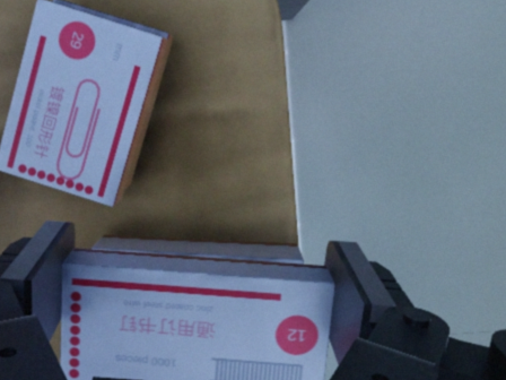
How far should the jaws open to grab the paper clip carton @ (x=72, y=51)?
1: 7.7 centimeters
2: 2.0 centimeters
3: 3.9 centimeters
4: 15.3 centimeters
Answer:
3: 3.9 centimeters
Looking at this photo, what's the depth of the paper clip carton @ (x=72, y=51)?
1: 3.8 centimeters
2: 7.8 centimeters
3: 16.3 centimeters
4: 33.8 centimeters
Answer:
3: 16.3 centimeters
